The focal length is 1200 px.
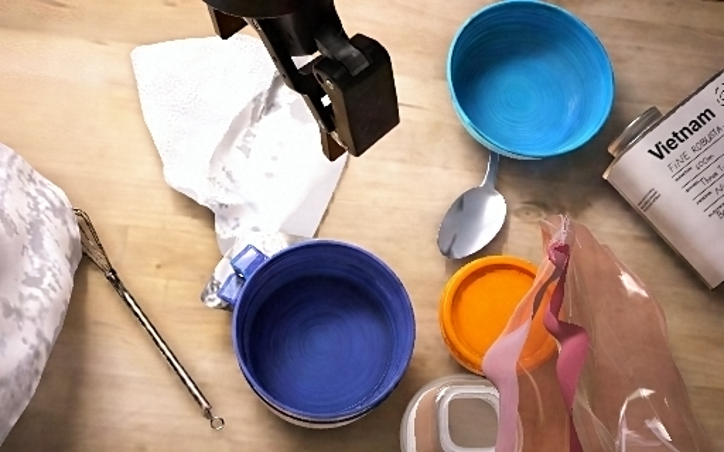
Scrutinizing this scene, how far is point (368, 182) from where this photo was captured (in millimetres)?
820

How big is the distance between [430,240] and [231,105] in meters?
0.165

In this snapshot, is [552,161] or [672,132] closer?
[672,132]

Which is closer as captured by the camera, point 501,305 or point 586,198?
point 501,305

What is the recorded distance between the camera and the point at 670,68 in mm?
867

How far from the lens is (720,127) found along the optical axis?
78.6 cm

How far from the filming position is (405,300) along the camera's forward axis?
717 mm

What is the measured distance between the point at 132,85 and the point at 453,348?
0.950 ft

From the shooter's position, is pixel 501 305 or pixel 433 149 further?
pixel 433 149

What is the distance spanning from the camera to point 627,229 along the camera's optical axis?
0.823 metres

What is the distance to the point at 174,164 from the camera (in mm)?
797

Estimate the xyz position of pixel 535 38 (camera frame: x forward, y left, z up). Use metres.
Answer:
(0.851, -0.123, 0.133)

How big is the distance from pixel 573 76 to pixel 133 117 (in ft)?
1.015

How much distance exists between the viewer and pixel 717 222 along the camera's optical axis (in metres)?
0.765

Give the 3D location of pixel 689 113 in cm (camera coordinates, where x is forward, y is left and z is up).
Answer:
(78.8, -21.5, 7.4)

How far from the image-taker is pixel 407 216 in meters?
0.814

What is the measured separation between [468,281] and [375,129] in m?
0.253
